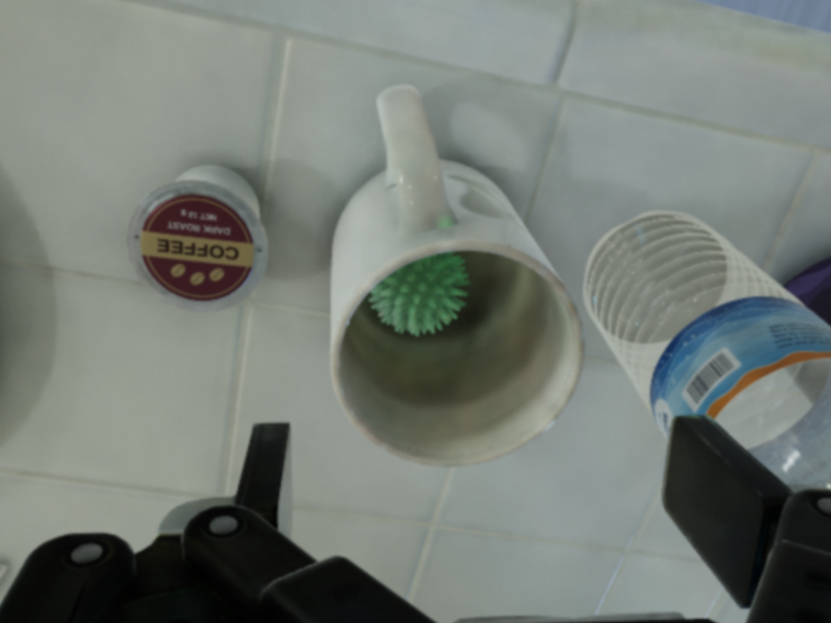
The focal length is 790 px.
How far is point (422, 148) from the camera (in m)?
0.239
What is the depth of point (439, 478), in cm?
40.6
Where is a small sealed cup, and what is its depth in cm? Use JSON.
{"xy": [213, 267], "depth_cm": 29.2}
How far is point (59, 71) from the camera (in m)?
0.299
